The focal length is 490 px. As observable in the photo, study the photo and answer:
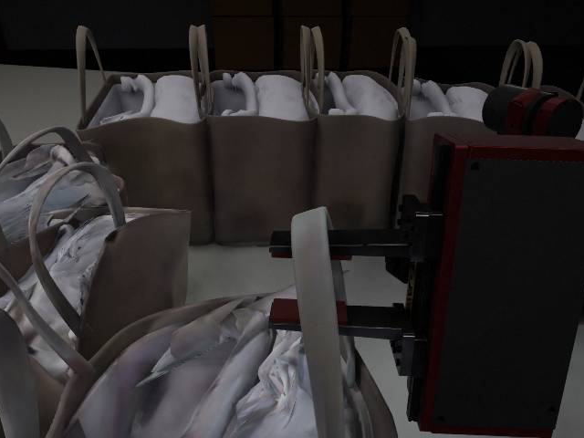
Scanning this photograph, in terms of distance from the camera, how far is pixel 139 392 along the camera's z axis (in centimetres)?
45.7

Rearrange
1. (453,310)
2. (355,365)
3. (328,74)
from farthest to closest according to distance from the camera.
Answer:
1. (328,74)
2. (355,365)
3. (453,310)

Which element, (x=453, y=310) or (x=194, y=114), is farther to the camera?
(x=194, y=114)

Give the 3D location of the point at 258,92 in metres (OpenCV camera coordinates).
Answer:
(-0.073, -0.278, 1.090)

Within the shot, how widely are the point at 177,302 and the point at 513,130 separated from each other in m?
0.505

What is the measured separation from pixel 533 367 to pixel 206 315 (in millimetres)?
251

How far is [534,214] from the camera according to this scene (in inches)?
9.12

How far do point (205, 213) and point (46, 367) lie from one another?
0.578m

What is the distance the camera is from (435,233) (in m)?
0.239

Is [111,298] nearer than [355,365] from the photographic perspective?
No

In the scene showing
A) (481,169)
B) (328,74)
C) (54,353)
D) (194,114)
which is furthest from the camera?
(328,74)

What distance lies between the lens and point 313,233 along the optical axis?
0.227 m

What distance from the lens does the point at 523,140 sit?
244 millimetres

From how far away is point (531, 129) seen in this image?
1.882 feet

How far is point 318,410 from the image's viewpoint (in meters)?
0.225

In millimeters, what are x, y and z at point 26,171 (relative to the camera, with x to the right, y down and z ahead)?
(-381, -69, 719)

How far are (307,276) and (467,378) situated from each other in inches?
4.36

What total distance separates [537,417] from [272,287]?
2.425 ft

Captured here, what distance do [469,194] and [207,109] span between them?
0.913 m

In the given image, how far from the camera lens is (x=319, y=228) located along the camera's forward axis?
0.227 metres

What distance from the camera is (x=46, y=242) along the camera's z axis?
61.6cm

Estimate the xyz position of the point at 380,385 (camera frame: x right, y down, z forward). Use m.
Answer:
(0.143, 0.270, 0.798)

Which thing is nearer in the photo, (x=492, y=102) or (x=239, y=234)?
(x=492, y=102)
